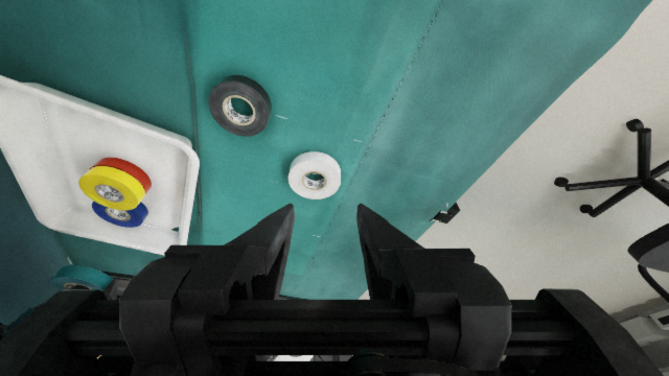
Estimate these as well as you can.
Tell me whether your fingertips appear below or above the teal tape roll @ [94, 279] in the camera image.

above

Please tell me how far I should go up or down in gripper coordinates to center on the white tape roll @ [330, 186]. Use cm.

down by 7.7 cm

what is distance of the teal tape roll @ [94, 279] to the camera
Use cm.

approximately 36.3 cm

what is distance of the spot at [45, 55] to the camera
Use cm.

approximately 27.4 cm

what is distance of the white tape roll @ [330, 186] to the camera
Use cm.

approximately 36.4 cm

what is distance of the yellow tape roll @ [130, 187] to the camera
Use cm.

approximately 35.8 cm

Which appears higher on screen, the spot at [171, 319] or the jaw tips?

the jaw tips

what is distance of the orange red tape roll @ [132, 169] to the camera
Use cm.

approximately 36.7 cm

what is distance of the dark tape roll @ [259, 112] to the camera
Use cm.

approximately 28.4 cm

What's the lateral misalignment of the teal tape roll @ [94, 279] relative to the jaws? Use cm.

left by 34.8 cm

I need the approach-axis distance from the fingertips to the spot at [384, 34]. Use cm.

approximately 16.6 cm

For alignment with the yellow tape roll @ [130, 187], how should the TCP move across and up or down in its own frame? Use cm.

left by 29.2 cm; down by 7.6 cm

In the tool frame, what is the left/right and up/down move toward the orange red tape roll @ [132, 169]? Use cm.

left by 29.6 cm; down by 5.6 cm

